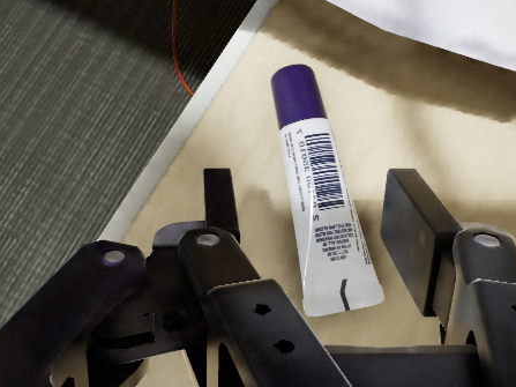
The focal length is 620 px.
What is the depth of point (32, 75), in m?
0.996
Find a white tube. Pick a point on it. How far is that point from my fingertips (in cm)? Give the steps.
Where the fingertips would meet: at (306, 198), depth ≈ 17.2 cm
White tube: at (338, 262), depth ≈ 19.8 cm
Forward = object depth - fingertip depth = 19.8 - 17.2 = 2.6 cm
Right of the fingertips ≈ 1.5 cm
Down from the fingertips ≈ 2.2 cm
Distance = √(forward² + right² + down²) = √(2.6² + 1.5² + 2.2²) = 3.7 cm
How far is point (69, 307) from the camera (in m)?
0.104
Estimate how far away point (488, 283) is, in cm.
10.2
